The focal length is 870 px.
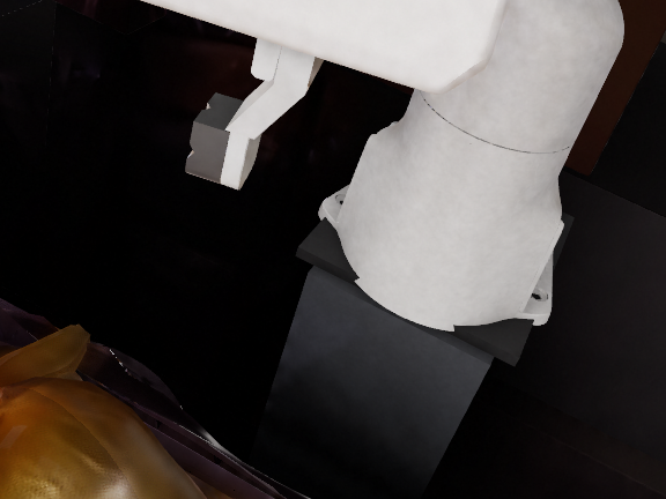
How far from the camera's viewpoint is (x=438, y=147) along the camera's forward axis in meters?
0.537

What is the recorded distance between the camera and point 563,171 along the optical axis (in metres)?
1.126

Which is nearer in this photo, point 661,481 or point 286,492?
point 286,492

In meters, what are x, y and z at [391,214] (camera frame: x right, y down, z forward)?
(0.039, -0.024, 0.580)

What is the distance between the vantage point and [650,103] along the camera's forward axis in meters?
1.368

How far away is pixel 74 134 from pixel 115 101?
120 millimetres

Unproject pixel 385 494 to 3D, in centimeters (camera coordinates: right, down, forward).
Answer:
(4.2, 19.3, 69.2)

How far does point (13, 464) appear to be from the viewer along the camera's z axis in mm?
317

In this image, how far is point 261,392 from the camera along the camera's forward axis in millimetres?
1490

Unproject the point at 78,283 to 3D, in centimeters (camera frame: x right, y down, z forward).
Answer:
(-44.9, 5.9, 154.5)

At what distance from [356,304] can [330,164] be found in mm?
687

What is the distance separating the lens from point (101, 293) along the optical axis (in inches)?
60.39

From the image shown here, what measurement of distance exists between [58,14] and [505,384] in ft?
2.942

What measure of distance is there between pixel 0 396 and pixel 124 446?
5.4 centimetres

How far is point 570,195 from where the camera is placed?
3.736 ft

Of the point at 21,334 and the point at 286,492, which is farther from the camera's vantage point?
the point at 21,334

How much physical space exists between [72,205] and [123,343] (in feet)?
0.918

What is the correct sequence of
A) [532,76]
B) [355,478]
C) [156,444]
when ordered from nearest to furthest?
[156,444] → [532,76] → [355,478]

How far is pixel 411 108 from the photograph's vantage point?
1.841ft

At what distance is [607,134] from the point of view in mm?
1039

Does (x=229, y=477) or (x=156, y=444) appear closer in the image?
(x=156, y=444)

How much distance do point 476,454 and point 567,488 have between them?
0.466 feet

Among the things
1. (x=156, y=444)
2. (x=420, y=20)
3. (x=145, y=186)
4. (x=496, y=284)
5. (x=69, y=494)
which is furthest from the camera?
(x=145, y=186)
